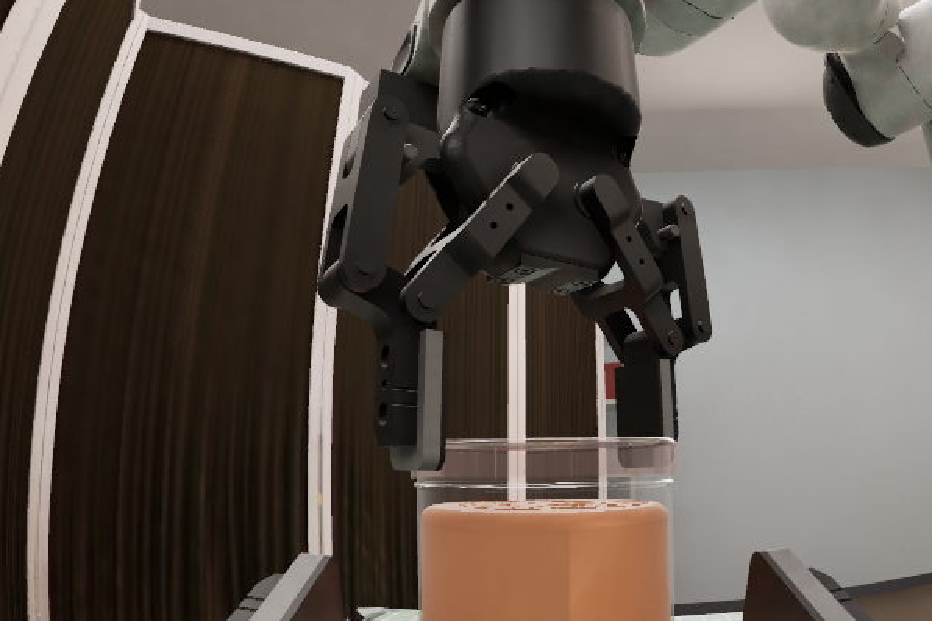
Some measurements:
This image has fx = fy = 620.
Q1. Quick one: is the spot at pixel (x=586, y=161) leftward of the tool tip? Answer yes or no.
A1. No

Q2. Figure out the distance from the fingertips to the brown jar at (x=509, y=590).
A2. About 2.6 cm.

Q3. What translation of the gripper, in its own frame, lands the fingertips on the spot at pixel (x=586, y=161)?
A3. You'd move 1.8 cm right, 10.5 cm up and 9.8 cm forward.

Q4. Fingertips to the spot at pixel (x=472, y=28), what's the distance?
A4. The gap is 17.3 cm.

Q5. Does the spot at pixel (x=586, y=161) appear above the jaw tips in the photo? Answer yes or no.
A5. Yes.

